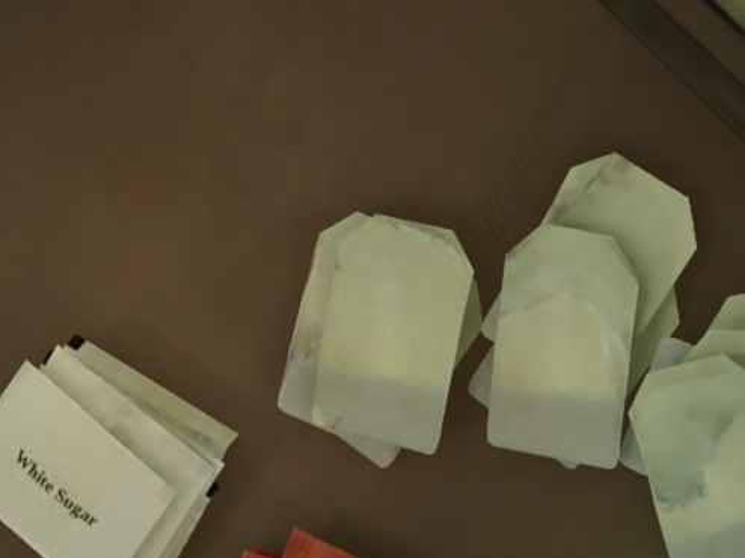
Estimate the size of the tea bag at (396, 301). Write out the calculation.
Physical size ≈ 6.1 cm
Endpoints: (369, 438), (413, 221)
Size in pixels = √((413 − 369)² + (438 − 221)²) = 221 px
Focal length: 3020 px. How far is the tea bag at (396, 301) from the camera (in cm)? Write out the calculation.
Distance from the camera = focal length × physical size ÷ size in pixels = 3020 × 6.1 ÷ 221 = 83.4 cm
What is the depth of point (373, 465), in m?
0.84
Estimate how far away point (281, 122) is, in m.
0.83
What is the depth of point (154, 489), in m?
0.83
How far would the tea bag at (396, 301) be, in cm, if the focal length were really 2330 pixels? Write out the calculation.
Distance from the camera = focal length × physical size ÷ size in pixels = 2330 × 6.1 ÷ 221 = 64.3 cm
